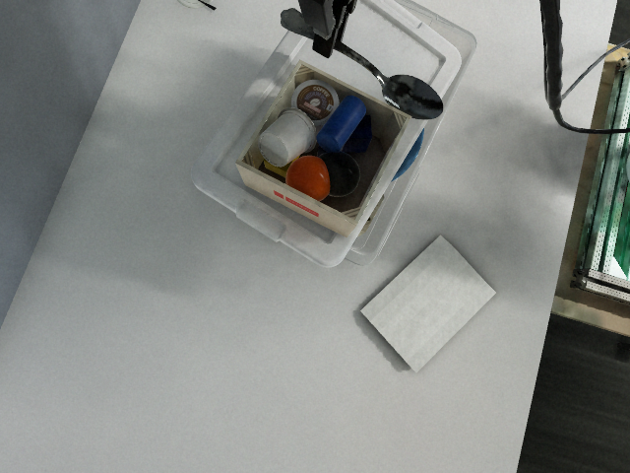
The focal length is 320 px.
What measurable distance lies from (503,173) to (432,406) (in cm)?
37.6

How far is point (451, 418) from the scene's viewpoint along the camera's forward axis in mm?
462

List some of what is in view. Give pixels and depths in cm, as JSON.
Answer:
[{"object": "metal spoon", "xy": [399, 93], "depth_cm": 36.0}, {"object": "grey rectangular slab", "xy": [399, 307], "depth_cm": 46.5}]

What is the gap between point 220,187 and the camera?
1.196 feet

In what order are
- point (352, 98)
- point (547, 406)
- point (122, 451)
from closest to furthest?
point (352, 98)
point (122, 451)
point (547, 406)

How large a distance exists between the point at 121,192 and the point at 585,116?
0.753m

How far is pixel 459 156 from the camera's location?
50.7 centimetres

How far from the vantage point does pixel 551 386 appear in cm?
150.0

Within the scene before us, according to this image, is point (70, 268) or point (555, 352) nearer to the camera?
point (70, 268)

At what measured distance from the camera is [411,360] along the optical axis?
0.456 metres

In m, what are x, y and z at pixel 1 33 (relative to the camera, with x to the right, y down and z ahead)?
(-0.333, -0.216, 0.350)

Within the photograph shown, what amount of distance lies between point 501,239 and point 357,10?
387 mm

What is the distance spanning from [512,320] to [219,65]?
607 millimetres

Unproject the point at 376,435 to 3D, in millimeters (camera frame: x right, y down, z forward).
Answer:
(89, 285, 457)

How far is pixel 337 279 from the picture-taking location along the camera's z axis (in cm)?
48.1

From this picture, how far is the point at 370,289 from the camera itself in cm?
48.0

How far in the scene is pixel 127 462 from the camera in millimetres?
446
